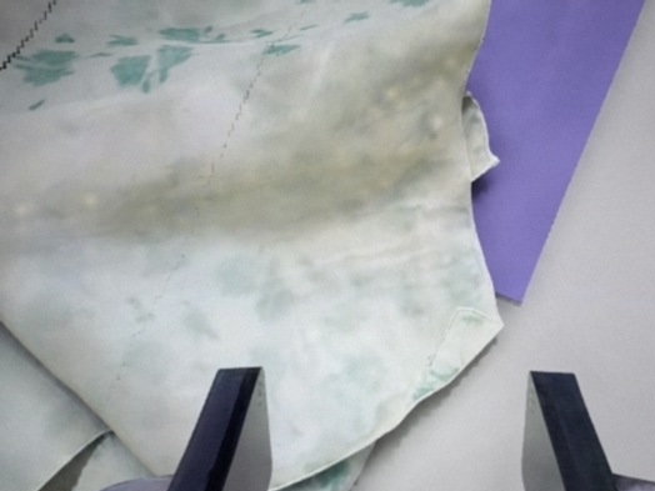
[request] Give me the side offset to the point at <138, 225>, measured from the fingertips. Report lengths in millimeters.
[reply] Roughly 73mm left.
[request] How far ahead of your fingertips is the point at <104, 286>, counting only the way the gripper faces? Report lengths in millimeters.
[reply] 92mm.
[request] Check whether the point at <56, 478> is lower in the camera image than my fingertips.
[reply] Yes.
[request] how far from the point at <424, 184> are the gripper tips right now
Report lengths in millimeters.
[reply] About 128mm straight-line.
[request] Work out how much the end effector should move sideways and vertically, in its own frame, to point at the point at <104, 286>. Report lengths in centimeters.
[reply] It's 8.3cm left and 1.9cm down.
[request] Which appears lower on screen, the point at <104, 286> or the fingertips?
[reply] The fingertips are lower in the picture.
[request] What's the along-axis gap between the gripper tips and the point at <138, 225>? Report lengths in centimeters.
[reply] Roughly 10.0cm.
